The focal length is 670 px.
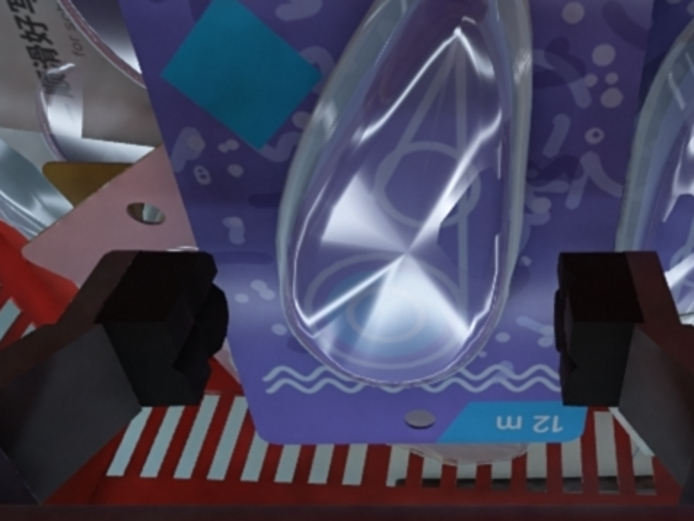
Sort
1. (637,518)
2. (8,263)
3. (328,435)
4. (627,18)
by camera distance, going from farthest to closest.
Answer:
(8,263)
(328,435)
(627,18)
(637,518)

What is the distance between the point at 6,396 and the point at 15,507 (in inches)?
0.98

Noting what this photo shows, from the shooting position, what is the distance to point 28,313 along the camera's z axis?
0.28 metres

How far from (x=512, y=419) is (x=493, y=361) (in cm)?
2.0

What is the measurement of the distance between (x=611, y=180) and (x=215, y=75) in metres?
0.07

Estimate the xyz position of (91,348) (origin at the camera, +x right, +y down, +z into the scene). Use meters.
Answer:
(-0.032, 0.011, 0.097)

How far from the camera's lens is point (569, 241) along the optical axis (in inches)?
4.53

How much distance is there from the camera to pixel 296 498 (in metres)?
0.28

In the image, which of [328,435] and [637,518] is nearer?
[637,518]

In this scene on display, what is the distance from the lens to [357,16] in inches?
3.73

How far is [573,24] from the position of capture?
0.09 m

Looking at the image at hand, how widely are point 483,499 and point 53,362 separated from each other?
0.685 feet

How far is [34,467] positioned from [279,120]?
57 mm

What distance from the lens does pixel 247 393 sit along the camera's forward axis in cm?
15.4

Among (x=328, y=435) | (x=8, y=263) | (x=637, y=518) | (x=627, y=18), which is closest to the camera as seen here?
(x=637, y=518)

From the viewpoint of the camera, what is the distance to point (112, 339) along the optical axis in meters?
0.10

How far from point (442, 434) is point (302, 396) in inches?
1.31

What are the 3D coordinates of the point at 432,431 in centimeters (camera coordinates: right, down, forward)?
(2.1, 3.9, 15.6)

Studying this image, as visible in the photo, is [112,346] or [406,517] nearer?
[406,517]

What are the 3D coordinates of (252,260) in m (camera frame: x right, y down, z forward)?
(-0.016, 0.000, 0.128)

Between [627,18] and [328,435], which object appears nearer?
[627,18]

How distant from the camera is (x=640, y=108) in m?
0.11

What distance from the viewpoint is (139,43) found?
0.339ft
